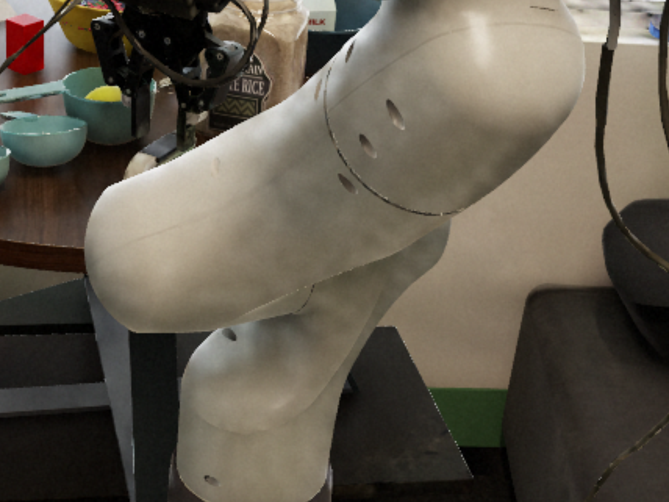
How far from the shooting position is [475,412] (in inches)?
105.75

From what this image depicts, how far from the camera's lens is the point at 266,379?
0.897m

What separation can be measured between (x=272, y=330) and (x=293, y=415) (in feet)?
0.202

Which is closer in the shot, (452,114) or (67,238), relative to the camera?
(452,114)

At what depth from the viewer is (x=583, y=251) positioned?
2535 mm

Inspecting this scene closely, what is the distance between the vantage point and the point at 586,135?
241.3 centimetres

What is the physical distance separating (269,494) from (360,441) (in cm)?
72.2

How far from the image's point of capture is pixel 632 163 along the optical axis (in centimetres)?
245.3

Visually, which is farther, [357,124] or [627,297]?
[627,297]

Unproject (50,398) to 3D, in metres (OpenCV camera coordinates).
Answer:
(-0.350, 0.181, 1.637)

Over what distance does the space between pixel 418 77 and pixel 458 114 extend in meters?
0.026

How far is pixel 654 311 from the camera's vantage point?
2071 millimetres

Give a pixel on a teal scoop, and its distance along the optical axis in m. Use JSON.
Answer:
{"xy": [22, 141], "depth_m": 1.202}

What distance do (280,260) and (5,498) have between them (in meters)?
0.830

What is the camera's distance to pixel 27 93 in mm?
1266

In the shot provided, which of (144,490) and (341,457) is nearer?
(144,490)

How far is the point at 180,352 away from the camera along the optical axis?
5.794 ft

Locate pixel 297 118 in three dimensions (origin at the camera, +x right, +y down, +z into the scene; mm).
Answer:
(-20, -72, 722)
